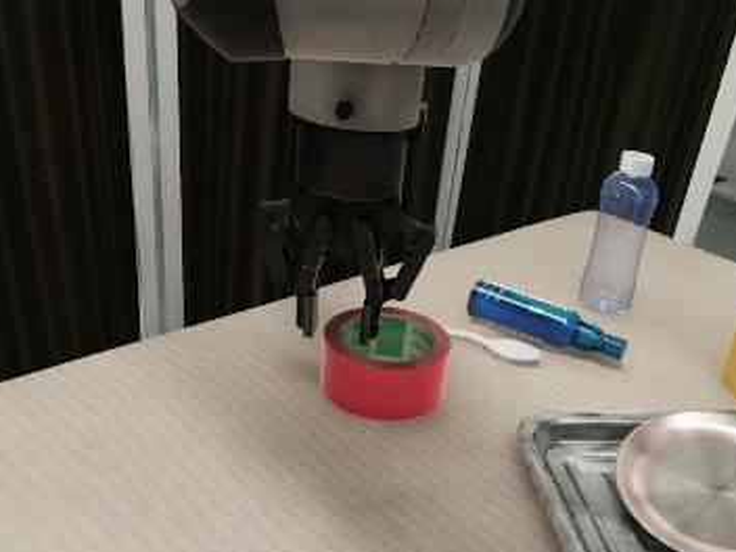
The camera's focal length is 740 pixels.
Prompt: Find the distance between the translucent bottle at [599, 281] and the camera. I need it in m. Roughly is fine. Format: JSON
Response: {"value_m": 0.74}

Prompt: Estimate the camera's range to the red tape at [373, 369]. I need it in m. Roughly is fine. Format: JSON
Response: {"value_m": 0.54}

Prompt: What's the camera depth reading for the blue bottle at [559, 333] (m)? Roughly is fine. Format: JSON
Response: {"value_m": 0.66}

